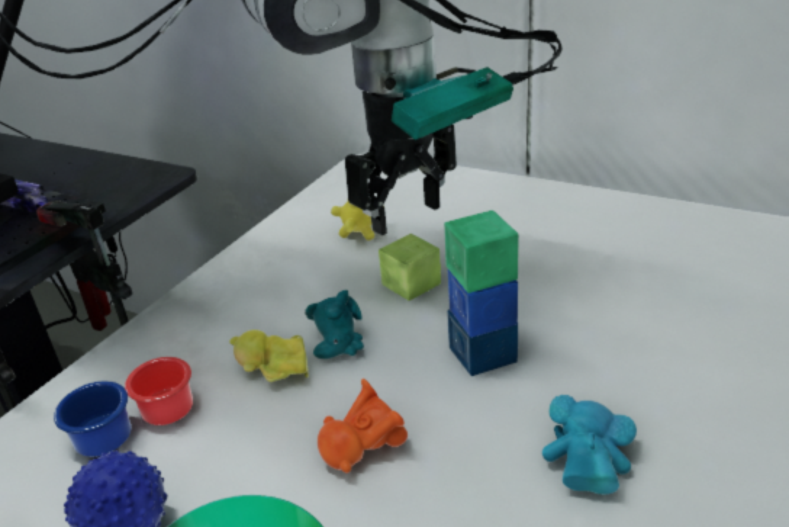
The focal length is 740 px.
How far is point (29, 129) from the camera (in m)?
1.904
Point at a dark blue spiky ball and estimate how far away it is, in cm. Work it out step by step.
Location: (96, 508)
Opposite edges: (68, 488), (162, 516)
Size in the image = √((162 - 68)² + (516 - 488)²) = 98 px
Real size ≈ 8.3 cm
Depth = focal length × real size / size in the image = 740 × 8.3 / 98 = 62.7 cm
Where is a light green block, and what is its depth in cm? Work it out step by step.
Location: (409, 272)
Opposite edges: (381, 281), (439, 252)
Size in the image = √((439 - 381)² + (281 - 252)²) = 65 px
Real size ≈ 8.4 cm
Depth = focal length × real size / size in the image = 740 × 8.4 / 65 = 95.6 cm
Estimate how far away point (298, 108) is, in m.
1.349
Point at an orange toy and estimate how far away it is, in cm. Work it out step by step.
Location: (376, 421)
Opposite edges: (329, 464), (388, 405)
Size in the image = √((388 - 329)² + (464 - 405)²) = 83 px
Real size ≈ 7.8 cm
Depth = focal length × real size / size in the image = 740 × 7.8 / 83 = 69.5 cm
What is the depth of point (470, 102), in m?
0.733
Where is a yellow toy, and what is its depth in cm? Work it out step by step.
Location: (251, 352)
Opposite edges: (235, 358), (305, 351)
Size in the image = √((305 - 235)² + (358 - 351)²) = 70 px
Real size ≈ 8.0 cm
Depth = focal length × real size / size in the image = 740 × 8.0 / 70 = 84.6 cm
